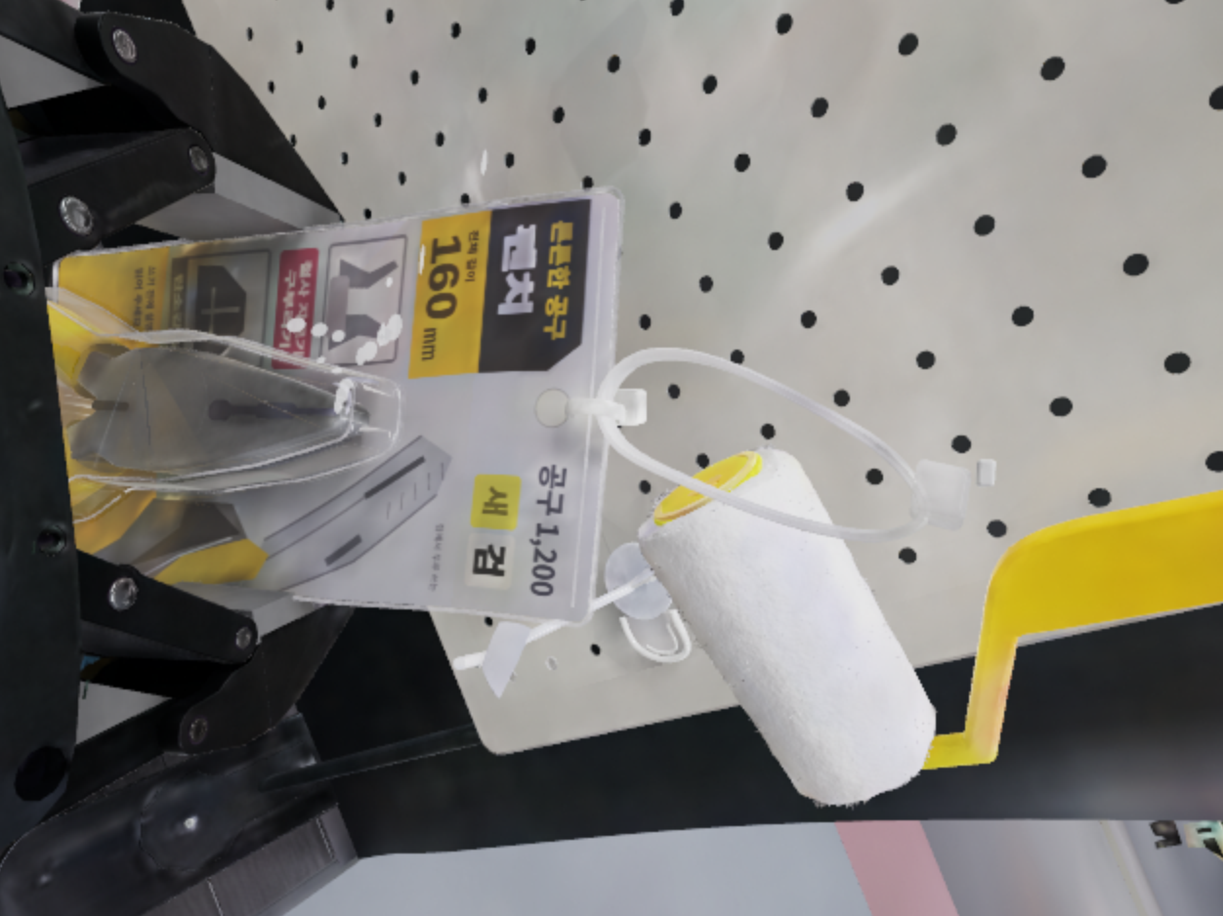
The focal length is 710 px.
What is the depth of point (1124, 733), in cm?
25.8
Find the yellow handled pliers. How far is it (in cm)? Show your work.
Location: (264, 416)
Endpoints: (484, 201), (537, 622)
Span in pixels = sqrt((537 - 484)**2 + (622 - 201)**2) = 424 px
Real span ~ 7.0 cm
Depth = focal length * real span / span in pixels = 710 * 7.0 / 424 = 11.7 cm
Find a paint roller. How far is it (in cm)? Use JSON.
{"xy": [823, 727], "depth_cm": 15.5}
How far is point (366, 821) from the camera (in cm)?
54.4
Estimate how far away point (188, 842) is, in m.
0.47
